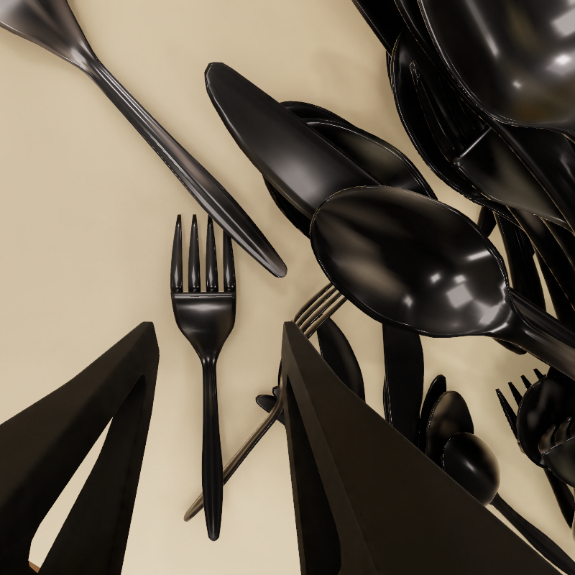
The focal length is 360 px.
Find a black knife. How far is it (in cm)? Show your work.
Location: (248, 121)
Edge pixels: (260, 173), (301, 120)
Span in pixels = √((301 - 260)² + (173 - 120)²) = 67 px
Physical span ≈ 1.3 cm
Distance from the camera = focal length · physical span / span in pixels = 360 · 1.3 / 67 = 7.0 cm
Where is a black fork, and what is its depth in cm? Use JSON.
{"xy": [213, 310], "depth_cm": 13.0}
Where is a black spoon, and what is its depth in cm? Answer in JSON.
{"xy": [560, 70], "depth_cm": 7.0}
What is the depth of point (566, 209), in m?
0.085
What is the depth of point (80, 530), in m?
0.078
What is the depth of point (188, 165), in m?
0.111
